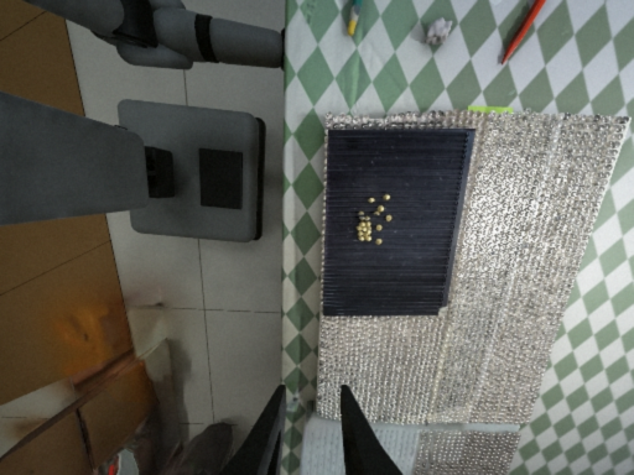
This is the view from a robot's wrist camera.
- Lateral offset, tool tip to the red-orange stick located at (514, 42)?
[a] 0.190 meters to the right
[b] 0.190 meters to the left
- a
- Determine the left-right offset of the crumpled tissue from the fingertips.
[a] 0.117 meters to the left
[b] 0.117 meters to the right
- b
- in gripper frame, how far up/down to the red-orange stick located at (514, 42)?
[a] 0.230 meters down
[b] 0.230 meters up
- b
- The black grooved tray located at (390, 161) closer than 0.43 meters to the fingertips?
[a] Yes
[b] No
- a
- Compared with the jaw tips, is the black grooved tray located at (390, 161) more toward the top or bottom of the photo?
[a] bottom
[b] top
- b
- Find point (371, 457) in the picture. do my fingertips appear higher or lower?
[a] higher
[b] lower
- a
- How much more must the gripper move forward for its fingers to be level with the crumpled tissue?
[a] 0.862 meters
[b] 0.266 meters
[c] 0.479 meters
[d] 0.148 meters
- d
